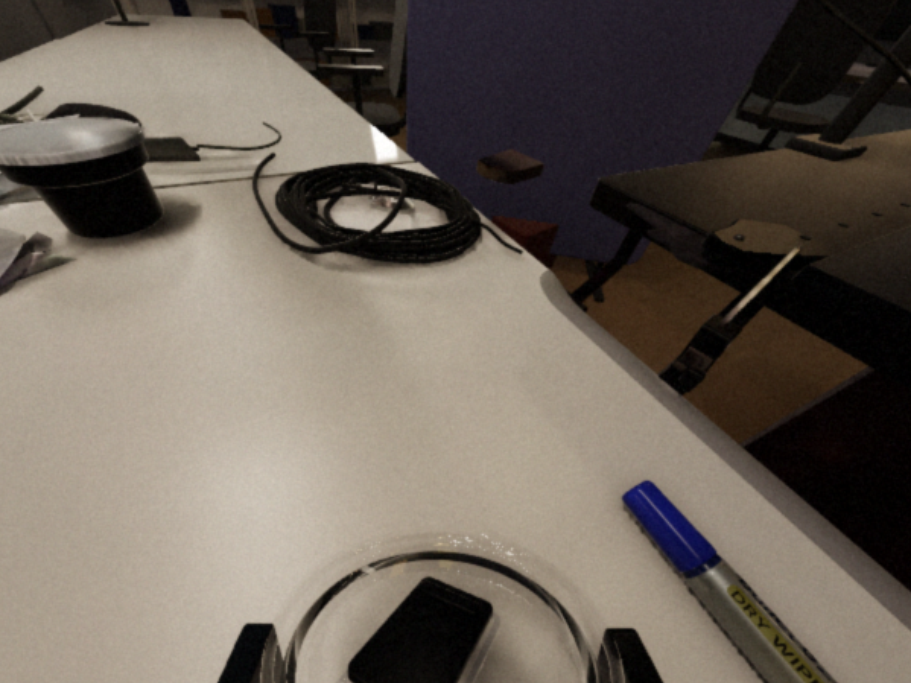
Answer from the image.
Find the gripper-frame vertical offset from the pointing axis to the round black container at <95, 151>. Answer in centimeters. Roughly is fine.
16 cm up
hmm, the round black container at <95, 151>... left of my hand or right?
left
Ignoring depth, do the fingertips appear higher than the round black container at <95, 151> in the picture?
no
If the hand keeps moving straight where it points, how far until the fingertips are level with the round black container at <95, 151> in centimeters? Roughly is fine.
approximately 24 cm
